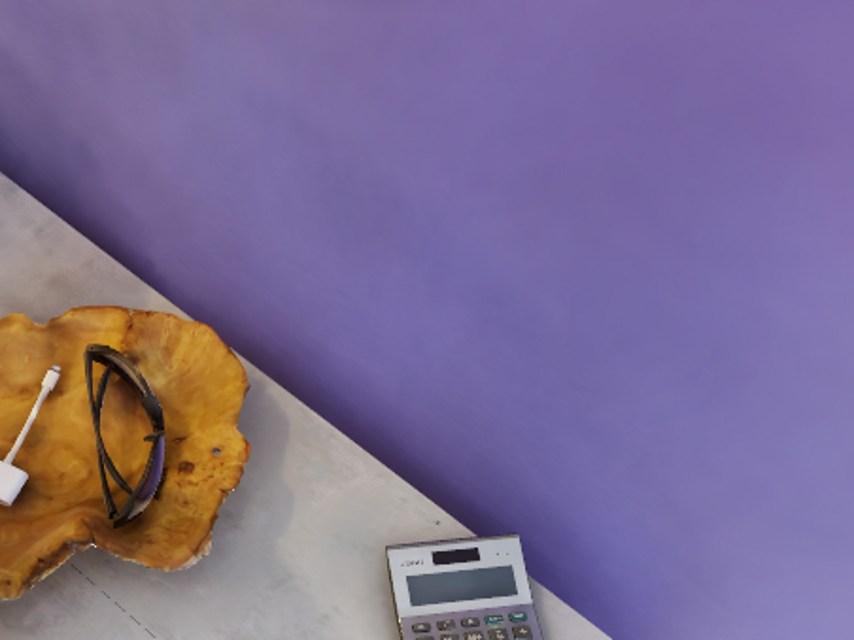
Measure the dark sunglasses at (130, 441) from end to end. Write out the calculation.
Actual size ≈ 11.8 cm
Endpoints: (116, 349), (141, 511)
Size in pixels = √((141 - 116)² + (511 - 349)²) = 164 px
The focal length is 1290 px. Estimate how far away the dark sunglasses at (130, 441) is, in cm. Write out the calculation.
Depth = focal length × actual size / size in pixels = 1290 × 11.8 / 164 = 92.8 cm
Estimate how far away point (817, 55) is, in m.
0.599
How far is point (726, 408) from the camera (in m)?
0.770
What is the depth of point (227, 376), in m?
0.960
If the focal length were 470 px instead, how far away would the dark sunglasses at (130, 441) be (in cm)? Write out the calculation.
Depth = focal length × actual size / size in pixels = 470 × 11.8 / 164 = 33.8 cm
